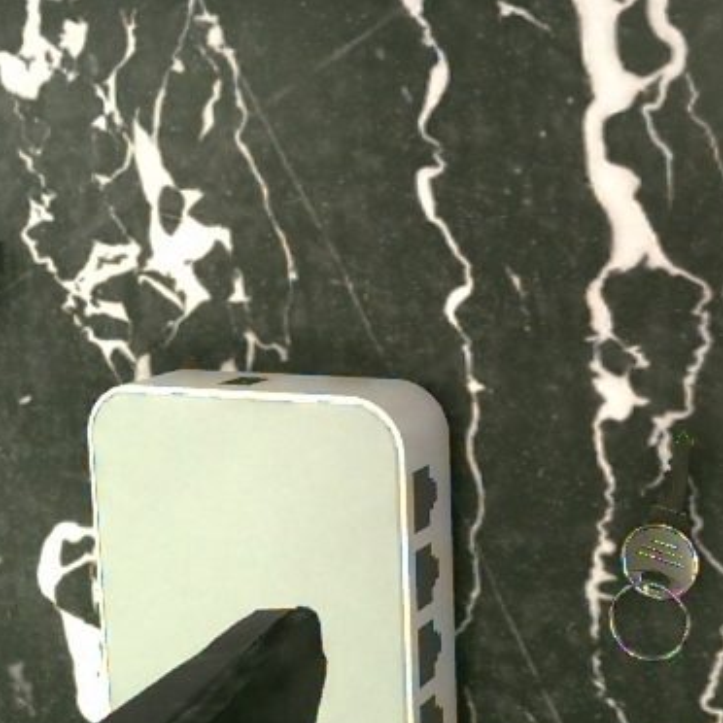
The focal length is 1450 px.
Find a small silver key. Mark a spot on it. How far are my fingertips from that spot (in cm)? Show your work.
Where the fingertips would meet: pixel (589, 604), depth ≈ 14.2 cm
Small silver key: pixel (654, 550), depth ≈ 27.3 cm
Ahead = object depth - fingertip depth = 27.3 - 14.2 = 13.1 cm
Right of the fingertips ≈ 1.6 cm
Down from the fingertips ≈ 1.1 cm
Straight-line distance = √(ahead² + right² + down²) = √(13.1² + 1.6² + 1.1²) = 13.2 cm
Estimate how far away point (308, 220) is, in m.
0.290
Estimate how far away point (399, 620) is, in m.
0.270
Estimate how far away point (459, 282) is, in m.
0.281
